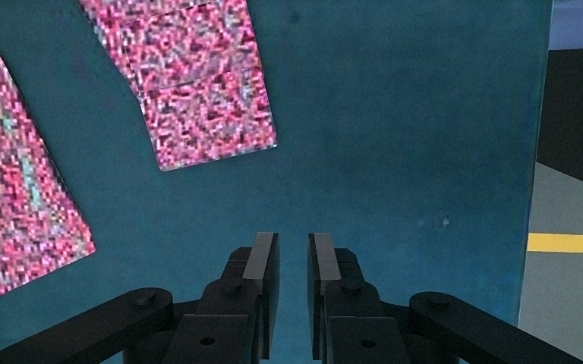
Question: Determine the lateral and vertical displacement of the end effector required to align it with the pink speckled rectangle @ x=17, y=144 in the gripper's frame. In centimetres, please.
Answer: 19.7 centimetres to the left, then 0.4 centimetres up

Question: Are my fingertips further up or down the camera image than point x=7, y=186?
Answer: Down

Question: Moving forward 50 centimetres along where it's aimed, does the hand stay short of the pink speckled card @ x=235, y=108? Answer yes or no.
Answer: No

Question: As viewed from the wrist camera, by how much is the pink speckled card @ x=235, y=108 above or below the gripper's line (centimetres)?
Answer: 2.9 centimetres up

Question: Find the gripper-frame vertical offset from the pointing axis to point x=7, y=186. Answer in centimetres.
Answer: 2.7 centimetres down

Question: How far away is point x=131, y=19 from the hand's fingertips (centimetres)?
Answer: 24.9 centimetres

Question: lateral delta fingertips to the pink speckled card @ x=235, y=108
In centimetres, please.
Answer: 4.2 centimetres to the left

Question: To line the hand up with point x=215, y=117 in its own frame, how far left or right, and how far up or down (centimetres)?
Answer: 5.7 centimetres to the left, then 2.3 centimetres up

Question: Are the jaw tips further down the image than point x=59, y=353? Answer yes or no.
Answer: No

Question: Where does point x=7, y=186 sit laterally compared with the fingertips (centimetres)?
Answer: 20.8 centimetres to the left

